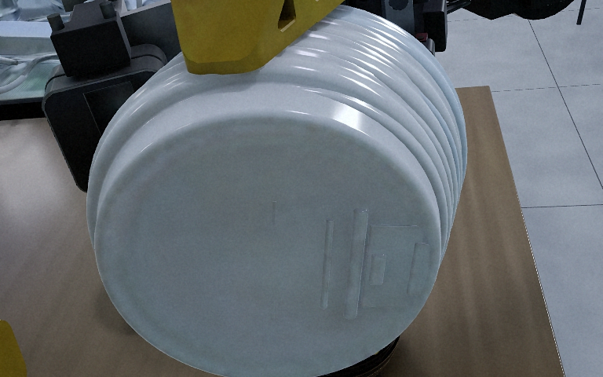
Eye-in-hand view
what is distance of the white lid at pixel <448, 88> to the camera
0.146 metres

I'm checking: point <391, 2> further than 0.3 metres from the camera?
No

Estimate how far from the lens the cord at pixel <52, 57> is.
0.741 metres

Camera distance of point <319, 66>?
0.120 metres

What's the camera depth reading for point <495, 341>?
0.396 metres

